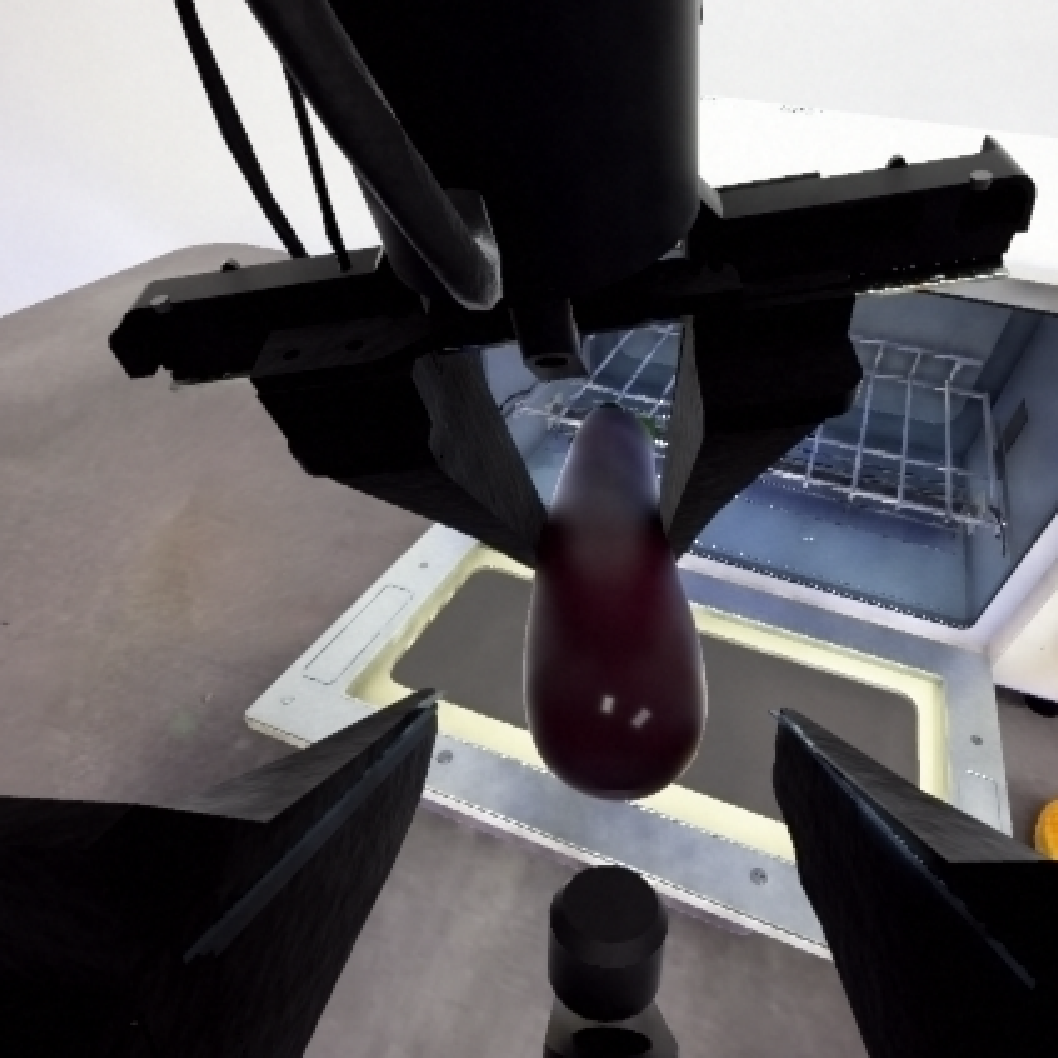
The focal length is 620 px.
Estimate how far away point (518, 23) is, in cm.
7.0
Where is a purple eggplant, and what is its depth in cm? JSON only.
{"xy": [616, 729], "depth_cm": 11.8}
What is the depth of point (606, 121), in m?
0.08
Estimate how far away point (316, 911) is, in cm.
9.1
